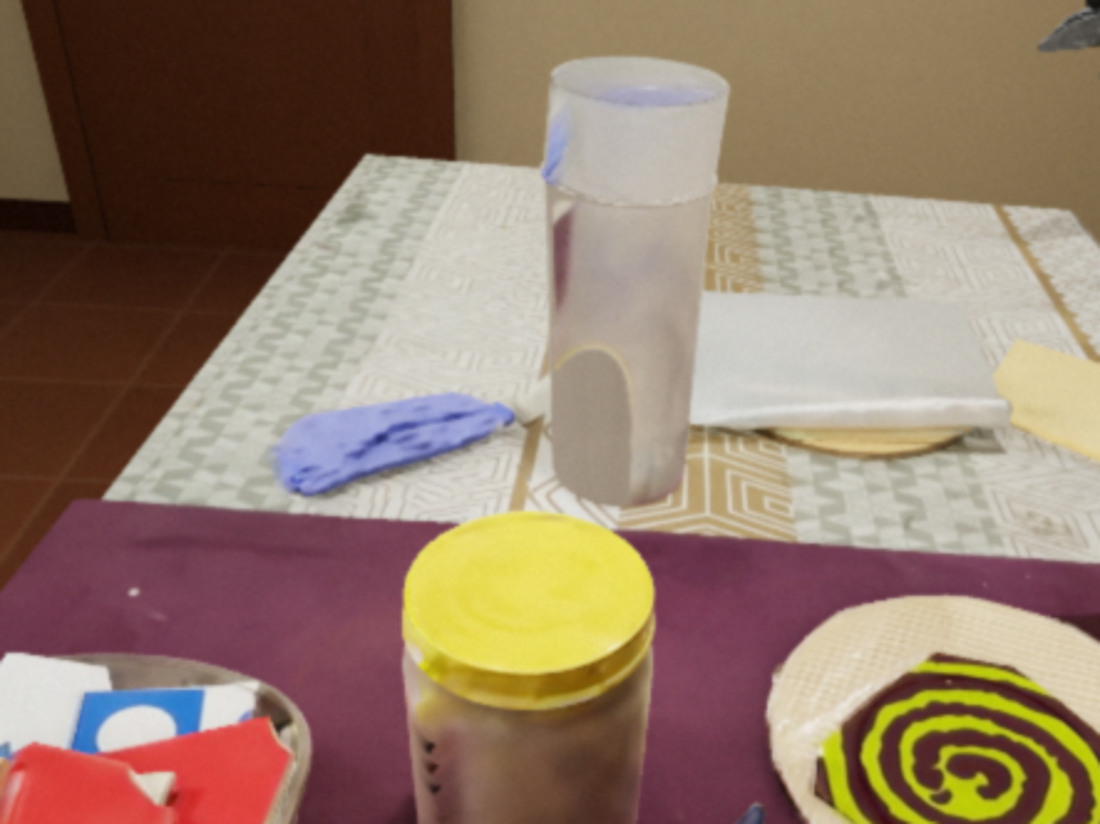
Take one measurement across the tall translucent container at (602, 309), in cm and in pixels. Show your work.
Actual size ≈ 8.3 cm
Edge pixels: (549, 342), (694, 350)
Size in pixels = √((694 - 549)² + (350 - 342)²) = 145 px
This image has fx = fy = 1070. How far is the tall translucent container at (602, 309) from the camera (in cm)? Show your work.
Distance from the camera = focal length × actual size / size in pixels = 1070 × 8.3 / 145 = 61.2 cm
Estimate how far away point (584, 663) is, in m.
0.348
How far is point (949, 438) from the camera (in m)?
0.731
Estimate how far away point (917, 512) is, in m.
0.668
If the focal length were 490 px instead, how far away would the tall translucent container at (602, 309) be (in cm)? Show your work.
Distance from the camera = focal length × actual size / size in pixels = 490 × 8.3 / 145 = 28.0 cm
